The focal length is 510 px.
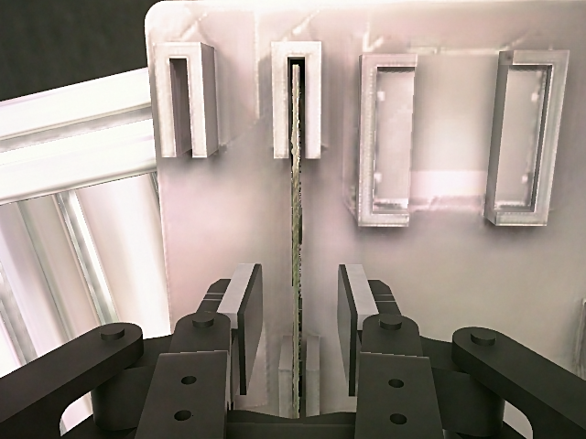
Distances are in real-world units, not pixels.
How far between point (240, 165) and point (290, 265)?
0.04 meters

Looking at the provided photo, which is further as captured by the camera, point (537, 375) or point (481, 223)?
point (481, 223)

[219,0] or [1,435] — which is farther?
[219,0]

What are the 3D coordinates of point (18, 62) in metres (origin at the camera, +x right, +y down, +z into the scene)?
(-0.534, -0.306, 0.994)

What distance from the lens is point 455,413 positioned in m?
0.10

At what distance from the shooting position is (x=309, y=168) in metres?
0.19

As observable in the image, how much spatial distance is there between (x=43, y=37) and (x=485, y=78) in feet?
3.34

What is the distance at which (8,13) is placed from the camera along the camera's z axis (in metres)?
0.97

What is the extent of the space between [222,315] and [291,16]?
0.11 meters

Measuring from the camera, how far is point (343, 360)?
0.14 meters

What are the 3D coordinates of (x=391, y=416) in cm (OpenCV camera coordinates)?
(1.4, 2.9, 7.4)

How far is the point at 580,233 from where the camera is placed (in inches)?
7.46

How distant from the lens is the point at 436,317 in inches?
7.89

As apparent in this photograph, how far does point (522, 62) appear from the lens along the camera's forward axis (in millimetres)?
162

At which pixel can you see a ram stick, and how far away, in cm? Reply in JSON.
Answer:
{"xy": [296, 226], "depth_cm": 16.1}

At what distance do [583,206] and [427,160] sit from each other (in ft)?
0.20

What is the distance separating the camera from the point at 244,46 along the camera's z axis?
0.18m

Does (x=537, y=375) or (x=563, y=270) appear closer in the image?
(x=537, y=375)
